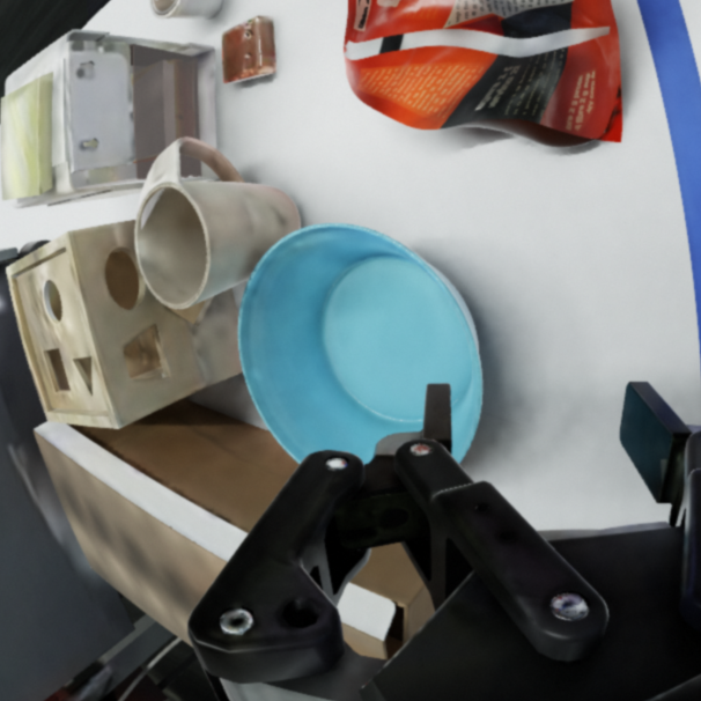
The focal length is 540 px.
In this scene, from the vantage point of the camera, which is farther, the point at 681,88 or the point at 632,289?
the point at 632,289

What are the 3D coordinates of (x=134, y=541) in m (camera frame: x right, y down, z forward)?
(-0.187, 0.160, 0.421)

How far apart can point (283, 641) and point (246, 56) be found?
0.399m

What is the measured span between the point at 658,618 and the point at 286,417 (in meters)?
0.334

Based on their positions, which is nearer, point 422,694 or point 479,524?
point 422,694

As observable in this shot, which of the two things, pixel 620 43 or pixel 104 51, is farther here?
pixel 104 51

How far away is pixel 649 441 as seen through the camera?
13.3 cm

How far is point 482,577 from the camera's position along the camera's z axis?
0.081 meters

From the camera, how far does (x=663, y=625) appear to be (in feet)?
0.215

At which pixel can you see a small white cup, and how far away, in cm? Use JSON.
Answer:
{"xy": [177, 0], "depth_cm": 34.7}

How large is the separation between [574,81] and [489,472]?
0.263 m

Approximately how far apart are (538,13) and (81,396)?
398 mm

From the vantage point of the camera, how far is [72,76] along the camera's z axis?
299mm

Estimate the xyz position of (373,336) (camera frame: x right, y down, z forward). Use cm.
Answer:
(1.6, -1.0, 38.9)

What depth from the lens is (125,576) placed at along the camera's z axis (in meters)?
0.480

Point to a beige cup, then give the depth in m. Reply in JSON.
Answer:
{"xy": [185, 262], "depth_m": 0.383}

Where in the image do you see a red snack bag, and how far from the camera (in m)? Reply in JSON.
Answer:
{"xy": [457, 57], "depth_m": 0.231}

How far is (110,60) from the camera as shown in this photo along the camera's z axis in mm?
320

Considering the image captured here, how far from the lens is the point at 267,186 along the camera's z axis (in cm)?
38.1

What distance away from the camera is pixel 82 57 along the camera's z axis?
0.302m
